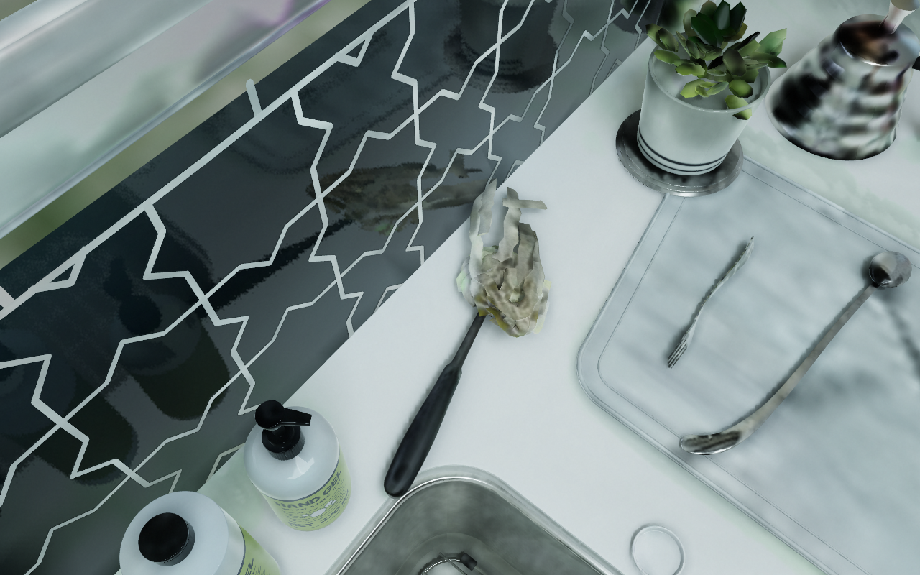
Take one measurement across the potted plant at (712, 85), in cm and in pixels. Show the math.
True size ≈ 17.2 cm
Edge pixels: (706, 172), (719, 3)
Size in the image = √((719 − 706)² + (172 − 3)²) = 169 px
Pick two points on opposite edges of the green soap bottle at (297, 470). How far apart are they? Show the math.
True size ≈ 6.2 cm
Edge pixels: (260, 492), (340, 447)
Size in the image = √((340 − 260)² + (492 − 447)²) = 92 px
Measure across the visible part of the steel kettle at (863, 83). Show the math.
True size ≈ 13.4 cm
Edge pixels: (824, 38), (898, 124)
Size in the image = √((898 − 824)² + (124 − 38)²) = 113 px
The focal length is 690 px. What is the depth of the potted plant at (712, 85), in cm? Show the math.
Distance from the camera = focal length × true size / size in the image = 690 × 17.2 / 169 = 70.2 cm
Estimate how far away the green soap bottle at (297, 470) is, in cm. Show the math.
Distance from the camera = focal length × true size / size in the image = 690 × 6.2 / 92 = 46.5 cm
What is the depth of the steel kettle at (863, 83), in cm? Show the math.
Distance from the camera = focal length × true size / size in the image = 690 × 13.4 / 113 = 81.8 cm
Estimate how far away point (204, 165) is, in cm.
38.0
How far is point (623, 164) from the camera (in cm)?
78.9
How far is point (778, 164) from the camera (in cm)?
79.9
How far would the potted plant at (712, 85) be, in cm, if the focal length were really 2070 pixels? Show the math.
Distance from the camera = focal length × true size / size in the image = 2070 × 17.2 / 169 = 210.7 cm
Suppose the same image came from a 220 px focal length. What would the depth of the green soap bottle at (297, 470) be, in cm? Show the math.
Distance from the camera = focal length × true size / size in the image = 220 × 6.2 / 92 = 14.8 cm
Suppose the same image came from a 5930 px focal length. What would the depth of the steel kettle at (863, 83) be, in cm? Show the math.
Distance from the camera = focal length × true size / size in the image = 5930 × 13.4 / 113 = 703.2 cm
